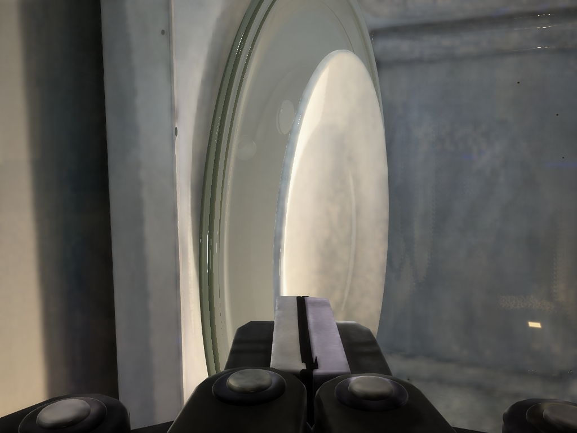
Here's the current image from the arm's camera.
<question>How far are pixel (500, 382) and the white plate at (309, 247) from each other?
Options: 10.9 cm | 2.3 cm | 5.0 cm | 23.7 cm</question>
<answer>23.7 cm</answer>
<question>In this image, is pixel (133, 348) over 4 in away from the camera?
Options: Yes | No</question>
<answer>Yes</answer>
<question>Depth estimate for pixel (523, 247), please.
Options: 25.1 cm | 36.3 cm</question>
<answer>36.3 cm</answer>
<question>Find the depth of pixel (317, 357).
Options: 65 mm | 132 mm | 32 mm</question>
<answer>65 mm</answer>
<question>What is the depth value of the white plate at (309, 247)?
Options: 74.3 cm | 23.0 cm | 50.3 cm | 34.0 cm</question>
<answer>23.0 cm</answer>
